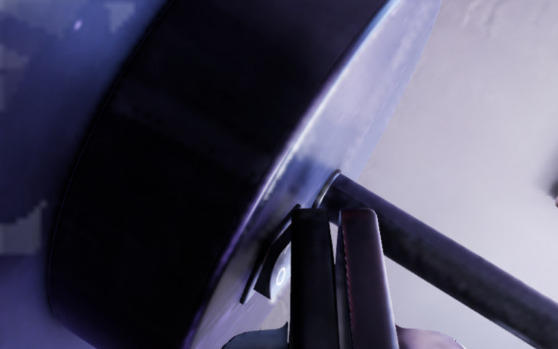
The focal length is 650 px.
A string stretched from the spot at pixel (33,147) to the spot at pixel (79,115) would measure 1 cm.
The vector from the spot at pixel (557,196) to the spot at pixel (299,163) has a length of 22 cm.
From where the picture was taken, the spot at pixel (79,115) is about 11 cm away.
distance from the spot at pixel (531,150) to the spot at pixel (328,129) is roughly 21 cm
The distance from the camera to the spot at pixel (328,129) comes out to 12 cm.
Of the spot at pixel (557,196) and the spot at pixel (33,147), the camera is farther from the spot at pixel (557,196).
